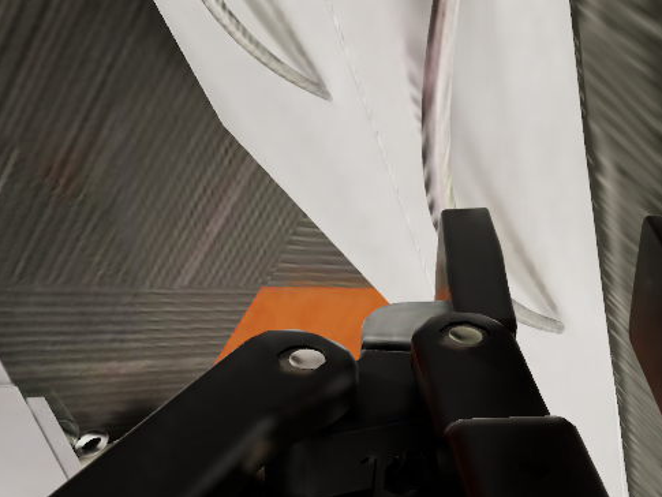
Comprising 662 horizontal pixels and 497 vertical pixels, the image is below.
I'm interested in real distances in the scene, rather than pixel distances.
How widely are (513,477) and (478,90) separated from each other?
0.242 metres

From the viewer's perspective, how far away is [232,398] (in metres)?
0.113

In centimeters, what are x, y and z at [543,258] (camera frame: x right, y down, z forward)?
(7.4, 0.3, 38.3)

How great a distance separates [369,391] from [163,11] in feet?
2.138

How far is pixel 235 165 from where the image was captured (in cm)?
103.9

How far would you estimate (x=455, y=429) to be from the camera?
0.339 ft

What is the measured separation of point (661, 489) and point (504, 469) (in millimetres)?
378

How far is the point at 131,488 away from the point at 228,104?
68.0 cm

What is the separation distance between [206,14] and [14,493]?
0.453 meters

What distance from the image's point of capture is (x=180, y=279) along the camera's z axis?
1.110 meters

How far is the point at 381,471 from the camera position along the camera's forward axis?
0.123 m

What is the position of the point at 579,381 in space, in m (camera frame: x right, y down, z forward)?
(0.102, 0.054, 0.452)

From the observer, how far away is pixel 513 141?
1.083 ft

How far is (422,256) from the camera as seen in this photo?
1.805 feet

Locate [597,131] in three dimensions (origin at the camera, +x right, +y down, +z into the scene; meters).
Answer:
(0.065, -0.028, 0.265)

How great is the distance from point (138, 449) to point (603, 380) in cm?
33.9

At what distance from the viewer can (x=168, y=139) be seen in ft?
3.165

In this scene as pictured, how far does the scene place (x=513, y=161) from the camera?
342 millimetres
